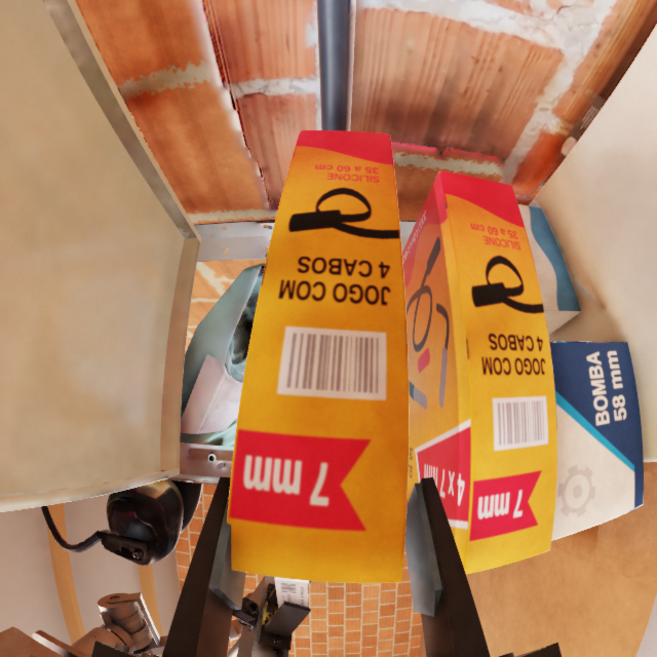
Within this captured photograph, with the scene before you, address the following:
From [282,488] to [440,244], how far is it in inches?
5.96

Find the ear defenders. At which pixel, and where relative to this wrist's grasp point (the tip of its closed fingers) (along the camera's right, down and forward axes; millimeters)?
(130,517), offset (-188, 118, 134)

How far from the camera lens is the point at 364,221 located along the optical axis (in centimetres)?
13.6

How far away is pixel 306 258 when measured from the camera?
0.126 metres

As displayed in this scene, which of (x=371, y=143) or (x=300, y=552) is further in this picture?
(x=371, y=143)

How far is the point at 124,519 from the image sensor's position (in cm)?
23.9

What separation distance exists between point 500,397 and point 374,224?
0.097m

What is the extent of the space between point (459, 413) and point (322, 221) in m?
0.108

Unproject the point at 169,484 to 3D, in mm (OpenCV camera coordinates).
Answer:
(-162, 158, 284)

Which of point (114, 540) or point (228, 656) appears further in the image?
point (228, 656)

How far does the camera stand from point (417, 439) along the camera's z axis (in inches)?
8.15

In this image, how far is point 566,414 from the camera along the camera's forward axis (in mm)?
154

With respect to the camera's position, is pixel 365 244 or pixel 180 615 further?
pixel 365 244

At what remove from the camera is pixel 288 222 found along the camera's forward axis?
13.5 centimetres

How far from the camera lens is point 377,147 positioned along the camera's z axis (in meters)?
0.164

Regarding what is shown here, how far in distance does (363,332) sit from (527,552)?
0.136 m

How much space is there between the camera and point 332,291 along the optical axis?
0.119 metres

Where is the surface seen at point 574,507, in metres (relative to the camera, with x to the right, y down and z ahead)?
(0.142, 0.104, 0.134)

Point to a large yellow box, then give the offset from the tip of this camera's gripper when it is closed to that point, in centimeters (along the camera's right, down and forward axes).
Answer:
(321, 357), offset (-0.2, -5.4, 0.2)
